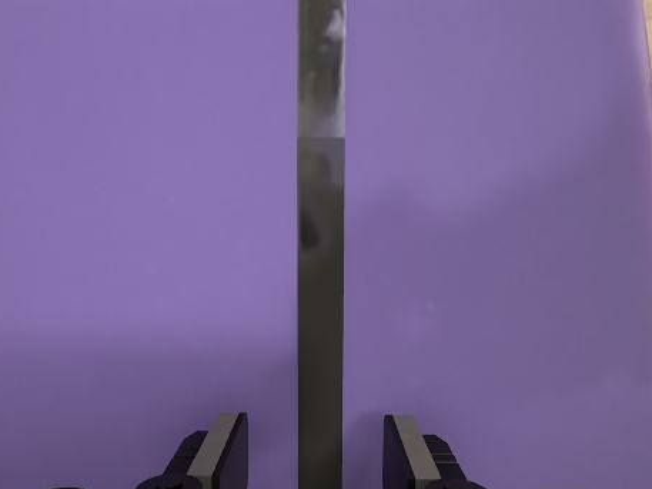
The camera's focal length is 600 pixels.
From the fingertips, the distance to the thin metal blade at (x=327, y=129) comes to 8.3cm.
To bring the tool in line with point (x=452, y=64), nudge it right.
Projected onto the approach axis, the distance from the fingertips to point (x=577, y=42) comes to 1.8cm.
